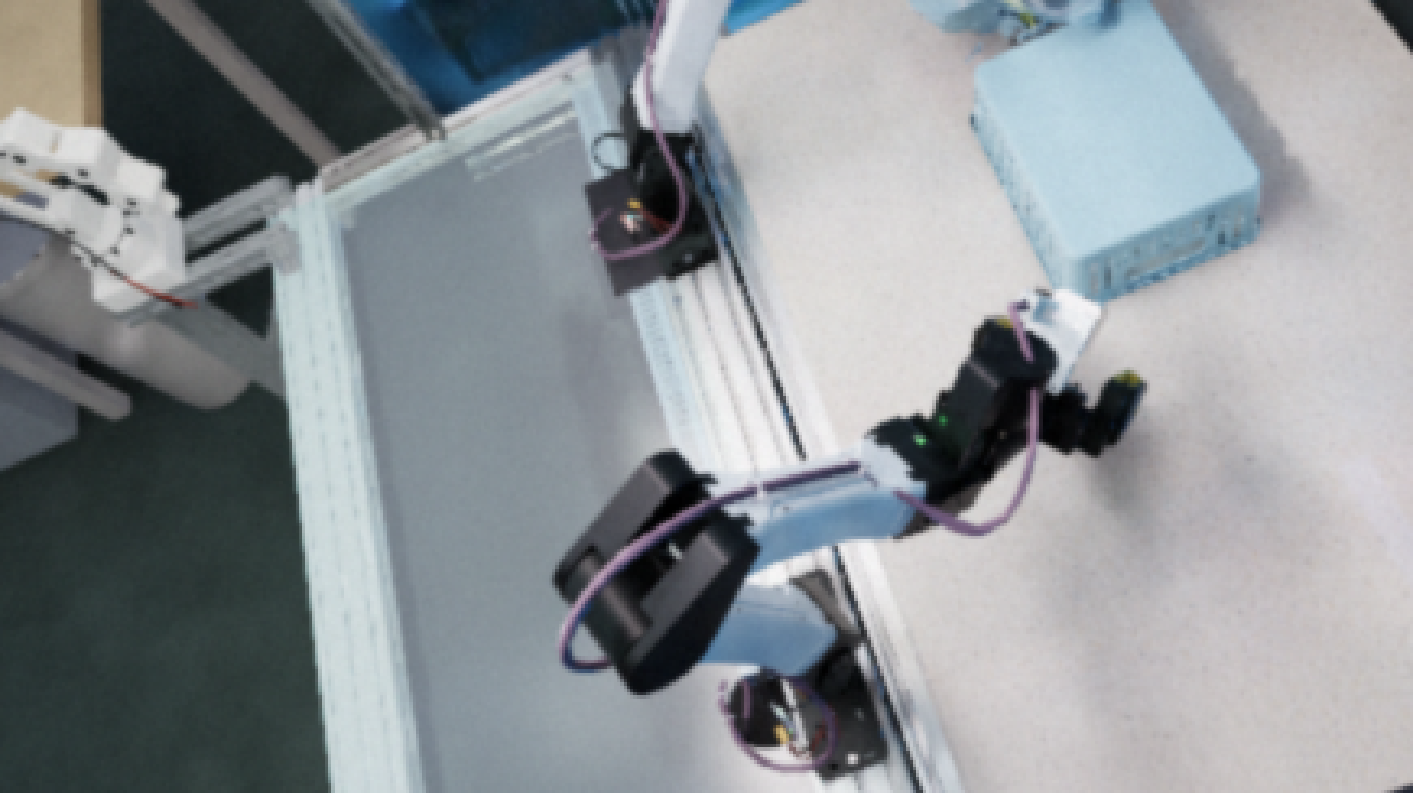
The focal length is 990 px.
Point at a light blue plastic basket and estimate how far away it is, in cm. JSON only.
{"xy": [1128, 86], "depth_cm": 100.4}
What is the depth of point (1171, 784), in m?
0.858
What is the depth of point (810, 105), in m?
1.207
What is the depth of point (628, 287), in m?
1.181
